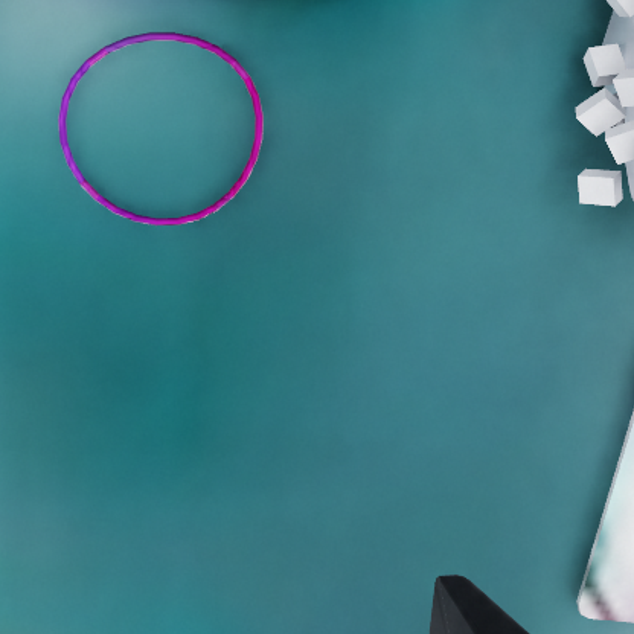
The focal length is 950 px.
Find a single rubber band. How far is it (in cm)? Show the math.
Pixel: (70, 86)
Endpoints: (58, 128), (263, 128)
Size in pixels = 263 - 58 = 205 px
Physical size ≈ 3.4 cm
Depth = focal length · physical size / size in pixels = 950 · 3.4 / 205 = 15.8 cm
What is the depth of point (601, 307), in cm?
17.0
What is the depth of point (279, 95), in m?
0.158
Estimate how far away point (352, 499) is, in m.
0.182
